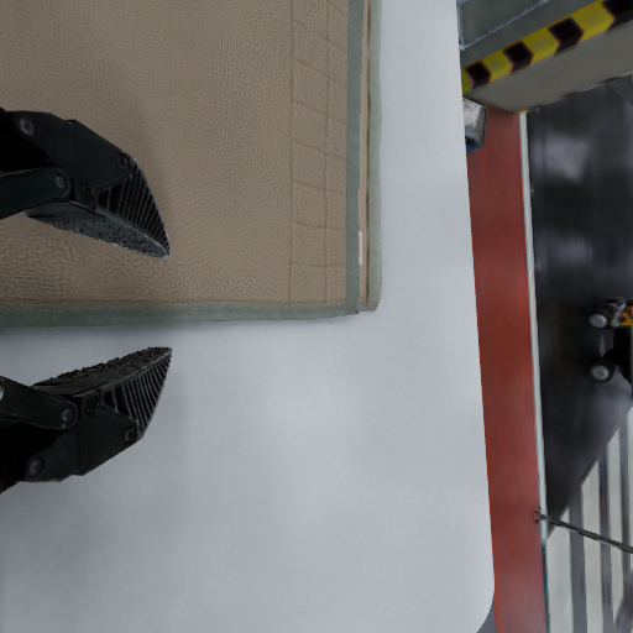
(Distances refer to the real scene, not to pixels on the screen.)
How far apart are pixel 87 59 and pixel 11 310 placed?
13.0 cm

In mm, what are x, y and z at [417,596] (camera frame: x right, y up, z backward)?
(107, -298, -411)

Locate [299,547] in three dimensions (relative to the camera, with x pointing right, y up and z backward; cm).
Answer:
(-1.3, -18.1, -30.5)

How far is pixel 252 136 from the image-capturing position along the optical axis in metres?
0.26

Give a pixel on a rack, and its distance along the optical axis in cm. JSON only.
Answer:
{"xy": [458, 4], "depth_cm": 151.2}

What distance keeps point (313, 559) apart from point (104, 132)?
33.2 cm

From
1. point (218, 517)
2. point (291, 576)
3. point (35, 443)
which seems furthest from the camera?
point (291, 576)

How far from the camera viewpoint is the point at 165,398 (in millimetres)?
234

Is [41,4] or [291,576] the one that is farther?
[291,576]

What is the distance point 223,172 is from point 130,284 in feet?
0.30

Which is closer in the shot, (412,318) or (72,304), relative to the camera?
(72,304)

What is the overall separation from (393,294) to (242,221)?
0.579 ft

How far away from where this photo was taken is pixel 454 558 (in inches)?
18.12

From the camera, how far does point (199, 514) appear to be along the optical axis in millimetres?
249

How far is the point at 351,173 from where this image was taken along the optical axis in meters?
0.32

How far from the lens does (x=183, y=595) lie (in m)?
0.24

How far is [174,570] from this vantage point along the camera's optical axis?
0.24 meters

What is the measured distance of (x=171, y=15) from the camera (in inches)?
8.73
